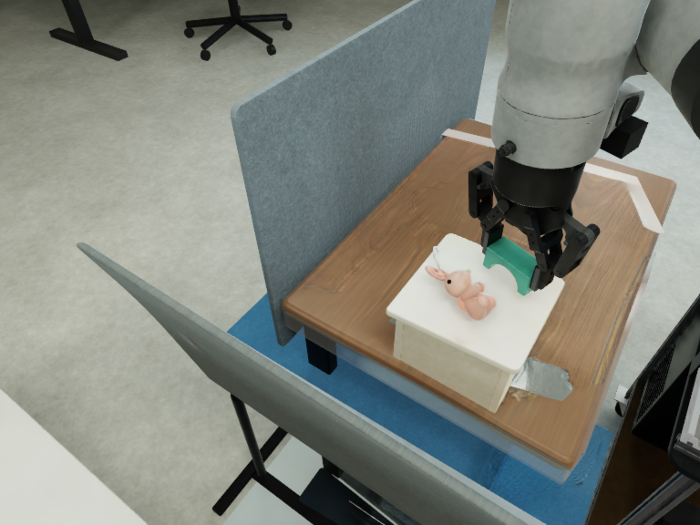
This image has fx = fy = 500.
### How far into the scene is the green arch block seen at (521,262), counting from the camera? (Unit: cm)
52.7cm

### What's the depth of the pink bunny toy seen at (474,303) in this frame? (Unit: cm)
50.2cm

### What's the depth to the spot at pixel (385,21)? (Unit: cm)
63.9cm

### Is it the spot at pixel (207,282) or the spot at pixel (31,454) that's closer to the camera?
the spot at pixel (31,454)

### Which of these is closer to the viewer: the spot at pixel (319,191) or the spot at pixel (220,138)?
the spot at pixel (319,191)

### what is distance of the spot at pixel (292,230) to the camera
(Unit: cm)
65.3cm

